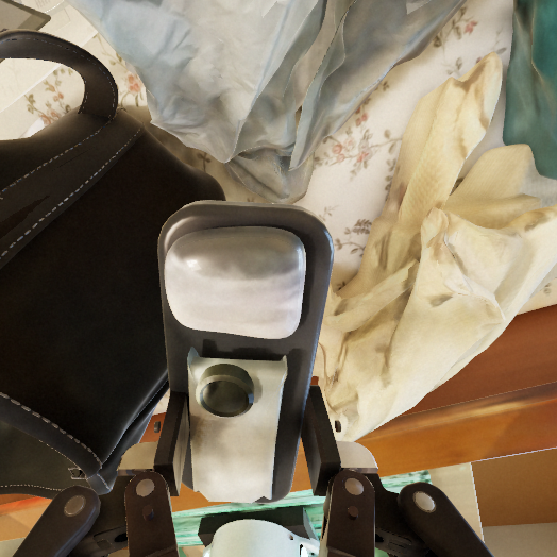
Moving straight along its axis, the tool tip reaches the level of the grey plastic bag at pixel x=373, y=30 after 20.4 centimeters.
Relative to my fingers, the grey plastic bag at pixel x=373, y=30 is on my right.
